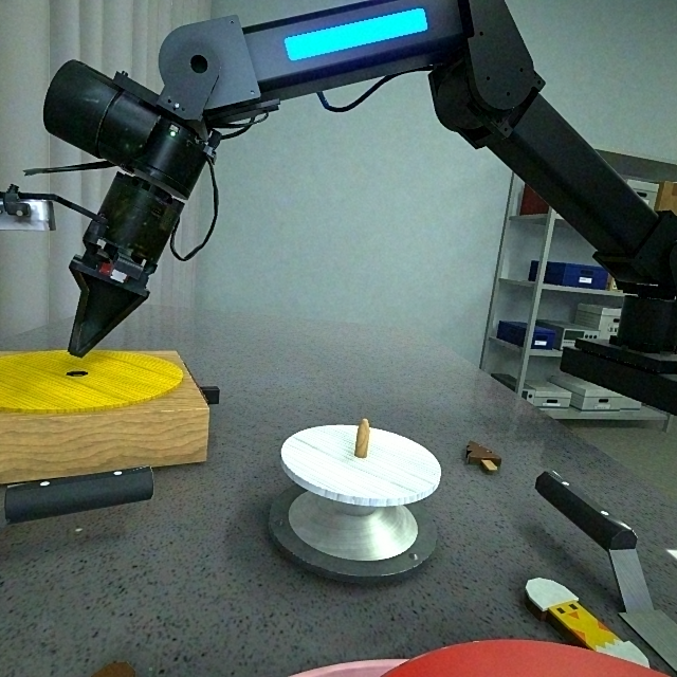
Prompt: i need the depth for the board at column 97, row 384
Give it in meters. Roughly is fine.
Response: Roughly 0.37 metres

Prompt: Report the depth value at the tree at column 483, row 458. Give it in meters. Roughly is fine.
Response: Roughly 0.41 metres

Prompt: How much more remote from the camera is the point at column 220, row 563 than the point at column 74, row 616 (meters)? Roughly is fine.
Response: Roughly 0.04 metres

